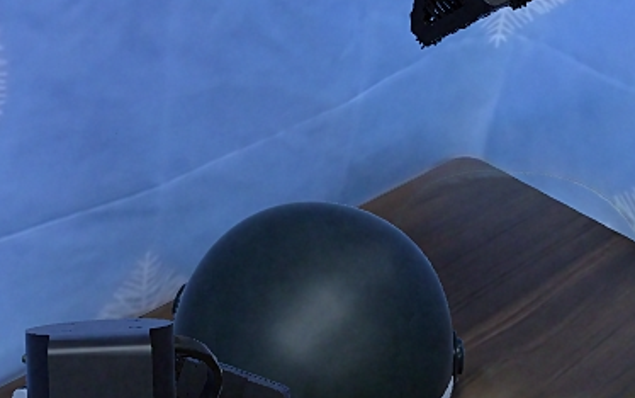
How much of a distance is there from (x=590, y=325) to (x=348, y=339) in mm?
317

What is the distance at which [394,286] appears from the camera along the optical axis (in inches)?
29.55

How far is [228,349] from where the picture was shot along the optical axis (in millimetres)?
727

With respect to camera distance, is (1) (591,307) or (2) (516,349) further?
(1) (591,307)

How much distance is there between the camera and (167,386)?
0.40 meters

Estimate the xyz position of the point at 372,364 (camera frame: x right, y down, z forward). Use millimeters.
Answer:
(38, 113, 721)

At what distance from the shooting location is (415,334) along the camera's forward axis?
746 mm

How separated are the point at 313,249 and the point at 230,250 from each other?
6.5 centimetres

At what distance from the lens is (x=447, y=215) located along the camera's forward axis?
107.4 cm

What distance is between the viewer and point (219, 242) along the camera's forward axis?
31.59 inches

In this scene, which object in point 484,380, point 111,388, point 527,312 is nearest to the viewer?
point 111,388

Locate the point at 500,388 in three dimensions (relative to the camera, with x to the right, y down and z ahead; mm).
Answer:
(150, 155, 866)

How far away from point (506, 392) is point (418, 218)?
25.0cm

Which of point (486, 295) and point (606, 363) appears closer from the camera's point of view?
point (606, 363)

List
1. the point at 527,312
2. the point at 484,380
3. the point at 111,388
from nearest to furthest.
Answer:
the point at 111,388 → the point at 484,380 → the point at 527,312

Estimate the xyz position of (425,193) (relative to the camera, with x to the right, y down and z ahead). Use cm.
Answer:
(11.3, -0.6, 110.5)

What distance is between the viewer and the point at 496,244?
40.88 inches

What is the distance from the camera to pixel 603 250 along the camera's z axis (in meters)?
1.04

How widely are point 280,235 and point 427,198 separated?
14.18 inches

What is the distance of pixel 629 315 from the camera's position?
3.154 feet

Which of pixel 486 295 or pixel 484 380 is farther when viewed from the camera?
pixel 486 295

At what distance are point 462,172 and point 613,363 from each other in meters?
0.31

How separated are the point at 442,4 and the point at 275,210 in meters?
0.23
